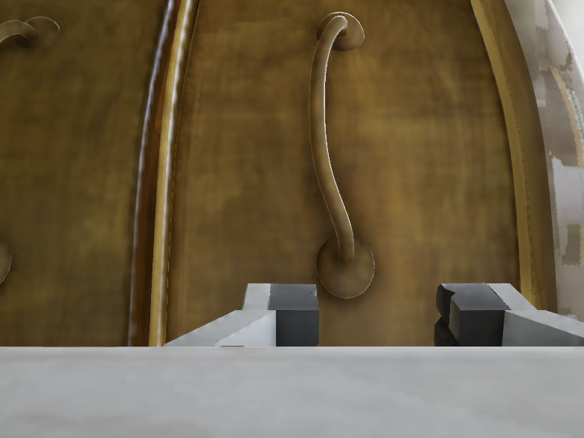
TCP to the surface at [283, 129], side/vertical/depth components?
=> left: 0.8 inches, up: 1.3 inches and forward: 2.8 inches
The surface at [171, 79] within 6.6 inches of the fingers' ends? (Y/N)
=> Y
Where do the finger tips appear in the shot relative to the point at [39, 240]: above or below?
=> below
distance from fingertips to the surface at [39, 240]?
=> 4.5 inches
